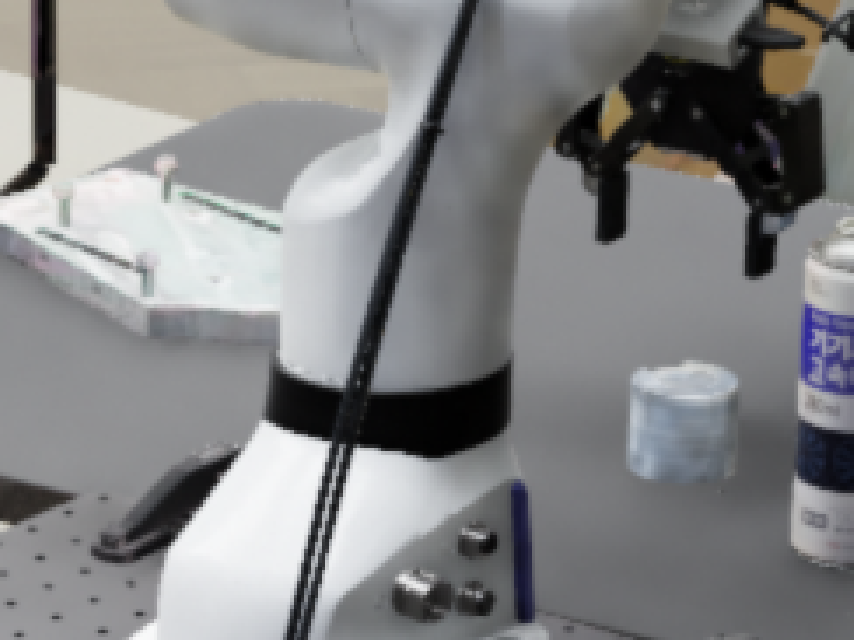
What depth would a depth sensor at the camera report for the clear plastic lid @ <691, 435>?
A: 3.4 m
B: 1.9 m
A: 3.4 m
